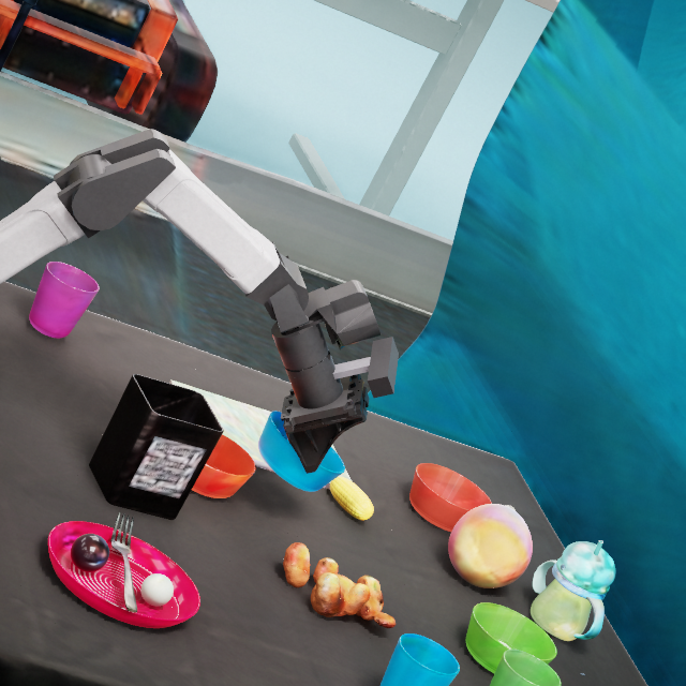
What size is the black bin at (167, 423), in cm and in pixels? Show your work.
True span ~ 16.8 cm
Opposite edges: (126, 508), (185, 388)
Apparent span = sqrt((185 - 126)**2 + (508 - 388)**2) = 134 px
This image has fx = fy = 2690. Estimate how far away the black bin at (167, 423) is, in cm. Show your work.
Distance = focal length * true span / apparent span = 2690 * 16.8 / 134 = 337.3 cm
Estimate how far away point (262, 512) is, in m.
3.371
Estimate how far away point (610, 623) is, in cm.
363.4
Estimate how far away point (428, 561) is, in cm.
348.7
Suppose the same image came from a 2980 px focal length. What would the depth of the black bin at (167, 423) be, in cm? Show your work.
Distance = focal length * true span / apparent span = 2980 * 16.8 / 134 = 373.6 cm
